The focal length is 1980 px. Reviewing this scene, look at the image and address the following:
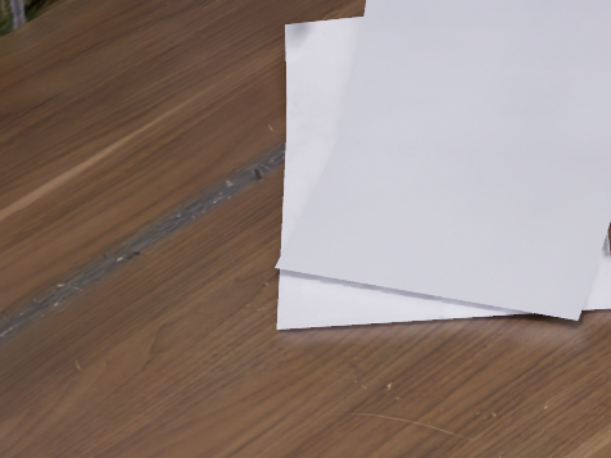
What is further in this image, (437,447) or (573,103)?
(573,103)

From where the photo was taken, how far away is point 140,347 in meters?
1.356

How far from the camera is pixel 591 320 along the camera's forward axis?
4.336 feet

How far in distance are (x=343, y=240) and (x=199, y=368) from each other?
0.140m

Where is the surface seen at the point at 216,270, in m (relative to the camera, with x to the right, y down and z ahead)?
(-0.063, 0.029, 1.397)

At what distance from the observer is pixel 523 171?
4.648 ft

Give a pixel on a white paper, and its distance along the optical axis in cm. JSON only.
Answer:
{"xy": [537, 98], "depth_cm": 144.5}

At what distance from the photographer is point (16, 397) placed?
1339mm

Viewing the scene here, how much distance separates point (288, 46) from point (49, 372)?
0.332m

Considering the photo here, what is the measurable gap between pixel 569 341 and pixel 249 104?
1.120 ft

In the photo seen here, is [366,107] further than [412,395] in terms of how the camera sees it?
Yes

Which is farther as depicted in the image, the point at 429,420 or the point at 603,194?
the point at 603,194

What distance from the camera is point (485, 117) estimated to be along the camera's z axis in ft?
4.749

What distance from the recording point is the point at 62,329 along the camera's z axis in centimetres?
137.7

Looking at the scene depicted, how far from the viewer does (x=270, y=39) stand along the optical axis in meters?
1.560

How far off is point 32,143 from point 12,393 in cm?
24.5

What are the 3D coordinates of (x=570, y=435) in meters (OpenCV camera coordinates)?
(0.169, 0.132, 1.258)

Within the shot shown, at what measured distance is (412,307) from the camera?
4.407ft
